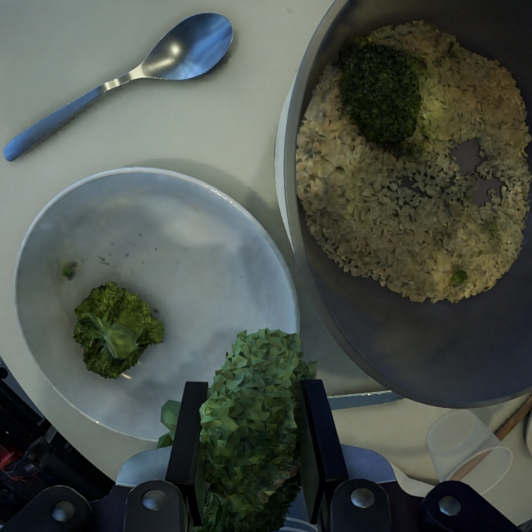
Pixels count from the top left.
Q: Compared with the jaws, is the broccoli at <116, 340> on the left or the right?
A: Left.
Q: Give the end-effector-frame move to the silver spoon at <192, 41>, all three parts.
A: Left 0.036 metres, up 0.138 metres, forward 0.152 metres.
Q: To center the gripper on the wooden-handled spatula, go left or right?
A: Right.
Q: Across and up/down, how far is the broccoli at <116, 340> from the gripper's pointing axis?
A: Left 0.076 metres, down 0.032 metres.
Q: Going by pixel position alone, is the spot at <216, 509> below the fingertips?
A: Yes.
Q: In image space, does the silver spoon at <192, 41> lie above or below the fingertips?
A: Above.
